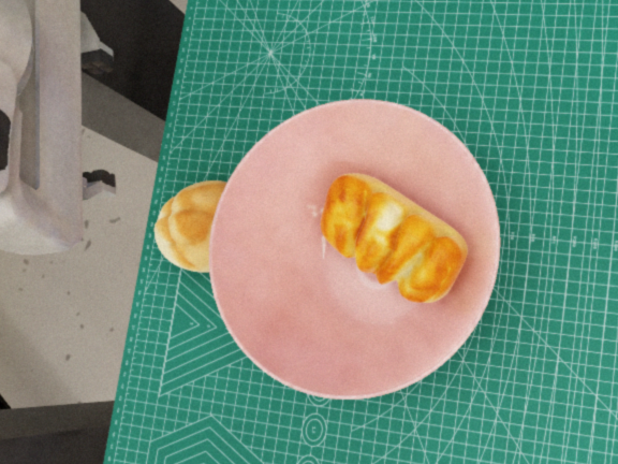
[request] Does the golden brown bread at pixel (357, 211) measure less than 140 millimeters from side to side? Answer yes or no.
[reply] Yes
[request] How far into the scene is the golden brown bread at pixel (357, 211), counting from the camera?
[reply] 507 millimeters from the camera.
[request] Measure the golden brown bread at pixel (357, 211) for me, longest side.
[reply] My estimate is 114 millimeters.
